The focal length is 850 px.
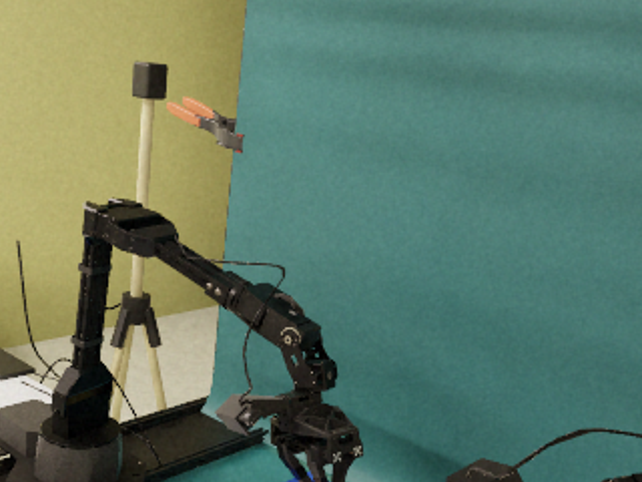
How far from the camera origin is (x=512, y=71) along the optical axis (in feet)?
4.005

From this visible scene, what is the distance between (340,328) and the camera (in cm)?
146.4

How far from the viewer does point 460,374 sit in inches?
51.86

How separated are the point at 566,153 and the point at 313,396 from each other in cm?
47.9

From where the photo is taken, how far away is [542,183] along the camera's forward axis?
1206mm

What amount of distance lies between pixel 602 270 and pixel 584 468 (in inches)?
11.12

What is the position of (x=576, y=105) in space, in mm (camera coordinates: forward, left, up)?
(1166, -339, 179)

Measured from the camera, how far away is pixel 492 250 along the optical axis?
1.264 m

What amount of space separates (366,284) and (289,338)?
1.324ft

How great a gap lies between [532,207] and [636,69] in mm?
225

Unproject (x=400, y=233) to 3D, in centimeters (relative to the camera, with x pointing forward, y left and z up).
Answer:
(136.6, -12.5, 1.0)

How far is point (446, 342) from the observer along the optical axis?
132.8 centimetres

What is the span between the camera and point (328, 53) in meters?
1.428

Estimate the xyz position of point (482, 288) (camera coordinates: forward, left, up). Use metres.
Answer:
(1.280, -0.239, -0.072)

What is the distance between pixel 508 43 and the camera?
122.1cm

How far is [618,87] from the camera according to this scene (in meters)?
1.129

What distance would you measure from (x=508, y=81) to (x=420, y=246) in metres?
0.282
